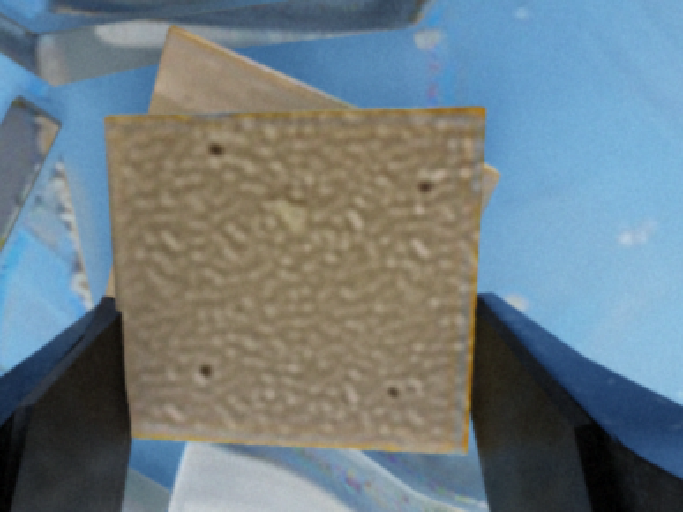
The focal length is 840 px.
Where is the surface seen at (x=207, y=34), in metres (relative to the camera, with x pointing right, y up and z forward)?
(-0.023, 0.038, 0.146)

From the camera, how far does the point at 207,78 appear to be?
0.471ft

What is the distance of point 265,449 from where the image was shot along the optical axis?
0.529 feet

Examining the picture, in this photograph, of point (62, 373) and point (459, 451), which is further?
point (459, 451)

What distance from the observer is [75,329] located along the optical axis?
0.413 feet

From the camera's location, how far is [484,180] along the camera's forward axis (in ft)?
0.503

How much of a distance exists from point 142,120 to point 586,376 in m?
0.075

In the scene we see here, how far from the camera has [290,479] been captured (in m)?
0.161

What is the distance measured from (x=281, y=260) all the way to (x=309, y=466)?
1.90 inches

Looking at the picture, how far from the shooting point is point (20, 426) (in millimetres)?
92

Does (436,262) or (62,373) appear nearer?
(62,373)

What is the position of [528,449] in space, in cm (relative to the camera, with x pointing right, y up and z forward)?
(2.4, -2.5, 11.0)

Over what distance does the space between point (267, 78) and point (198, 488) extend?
0.252 feet

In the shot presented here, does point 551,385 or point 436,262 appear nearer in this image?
point 551,385

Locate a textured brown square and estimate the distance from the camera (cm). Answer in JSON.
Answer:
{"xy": [299, 228], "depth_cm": 13.4}

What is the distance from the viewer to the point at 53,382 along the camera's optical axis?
100mm

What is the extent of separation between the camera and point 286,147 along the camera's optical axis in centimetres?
13.1

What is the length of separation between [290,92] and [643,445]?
8.7cm
